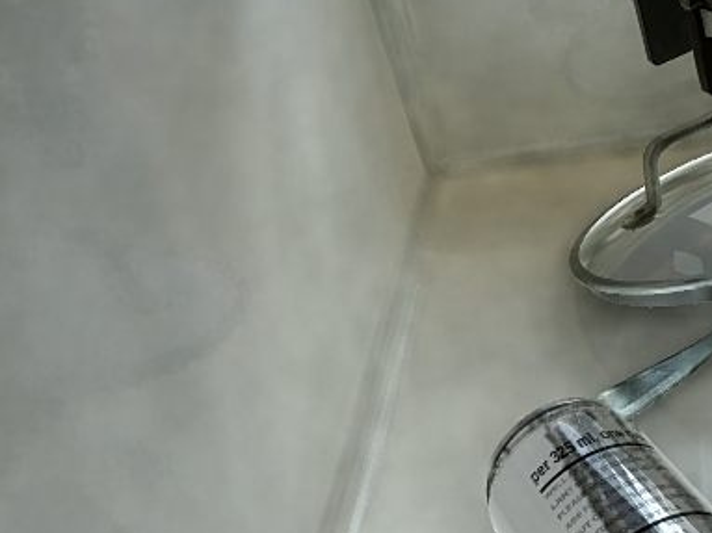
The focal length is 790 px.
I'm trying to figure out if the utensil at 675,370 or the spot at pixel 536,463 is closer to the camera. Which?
the spot at pixel 536,463
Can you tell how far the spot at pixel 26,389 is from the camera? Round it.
18cm
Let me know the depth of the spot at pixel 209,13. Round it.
28cm
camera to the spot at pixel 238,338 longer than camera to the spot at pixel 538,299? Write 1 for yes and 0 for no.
0
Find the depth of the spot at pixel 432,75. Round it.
49cm
